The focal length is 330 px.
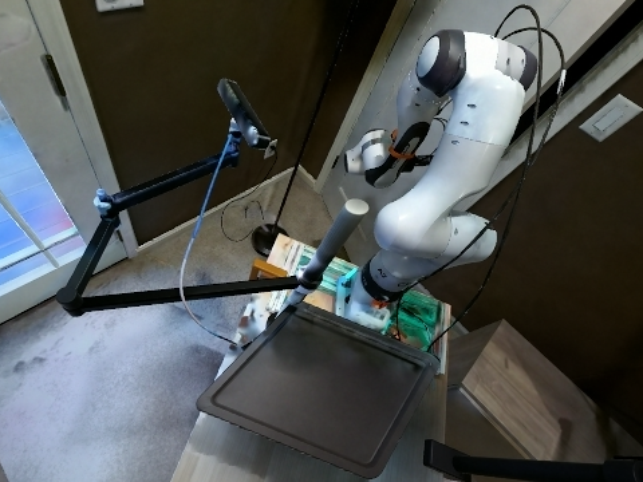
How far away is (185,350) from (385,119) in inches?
53.54

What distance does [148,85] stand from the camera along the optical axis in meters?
0.938

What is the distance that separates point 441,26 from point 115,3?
101.1 centimetres

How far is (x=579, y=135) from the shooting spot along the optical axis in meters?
1.151

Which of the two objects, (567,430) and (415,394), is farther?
(567,430)

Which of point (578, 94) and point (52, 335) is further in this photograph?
point (52, 335)

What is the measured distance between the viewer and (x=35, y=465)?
1.050 meters

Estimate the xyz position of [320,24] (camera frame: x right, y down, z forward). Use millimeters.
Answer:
(-13, -863, 1322)

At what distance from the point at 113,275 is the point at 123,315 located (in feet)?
0.704

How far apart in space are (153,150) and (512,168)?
4.344 ft

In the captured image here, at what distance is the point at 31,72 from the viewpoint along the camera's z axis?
0.693 meters

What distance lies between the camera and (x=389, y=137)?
3.344ft

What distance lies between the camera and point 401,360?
0.757m

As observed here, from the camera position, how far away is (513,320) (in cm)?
165.8

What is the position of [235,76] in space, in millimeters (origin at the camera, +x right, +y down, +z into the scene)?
(-326, -606, 1180)

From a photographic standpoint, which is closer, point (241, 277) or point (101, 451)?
point (101, 451)

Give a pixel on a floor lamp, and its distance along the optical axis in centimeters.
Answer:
(260, 236), 179.2 centimeters

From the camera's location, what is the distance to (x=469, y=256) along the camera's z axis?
0.707m
